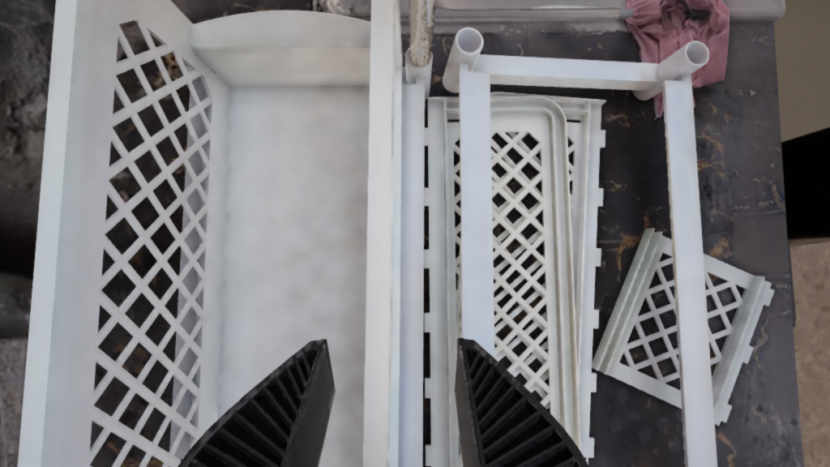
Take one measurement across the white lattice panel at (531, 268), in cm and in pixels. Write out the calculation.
Actual size ≈ 24.0 cm
Edge pixels: (524, 96), (537, 383)
Apparent size = √((537 − 524)² + (383 − 96)²) = 287 px
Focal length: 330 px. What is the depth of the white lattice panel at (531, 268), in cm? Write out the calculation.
Distance from the camera = focal length × actual size ÷ apparent size = 330 × 24.0 ÷ 287 = 27.6 cm
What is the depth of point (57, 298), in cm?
13.4
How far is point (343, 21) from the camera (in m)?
0.214
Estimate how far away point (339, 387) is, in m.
0.242
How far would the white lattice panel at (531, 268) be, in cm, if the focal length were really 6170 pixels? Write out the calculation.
Distance from the camera = focal length × actual size ÷ apparent size = 6170 × 24.0 ÷ 287 = 516.0 cm
